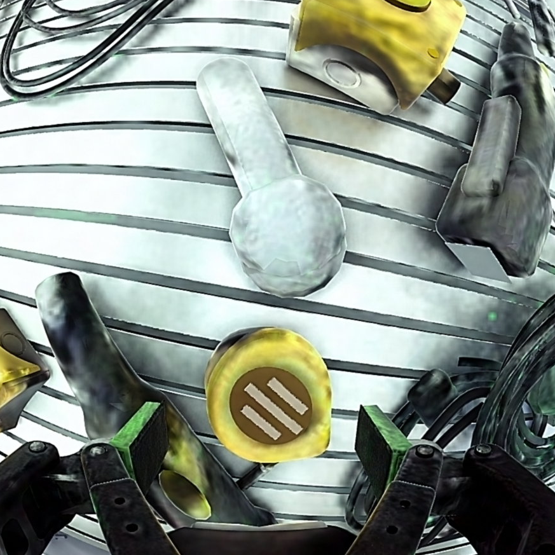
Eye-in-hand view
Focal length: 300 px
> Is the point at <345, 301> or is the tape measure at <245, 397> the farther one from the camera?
I'd go with the point at <345, 301>.
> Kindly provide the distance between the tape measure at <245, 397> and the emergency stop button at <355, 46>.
Just about 16.9 cm.
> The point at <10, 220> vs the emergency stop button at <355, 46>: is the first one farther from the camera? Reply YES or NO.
YES
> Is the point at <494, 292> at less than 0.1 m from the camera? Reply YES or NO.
NO
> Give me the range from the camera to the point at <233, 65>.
12.9 cm or so.
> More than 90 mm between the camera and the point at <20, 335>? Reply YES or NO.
YES
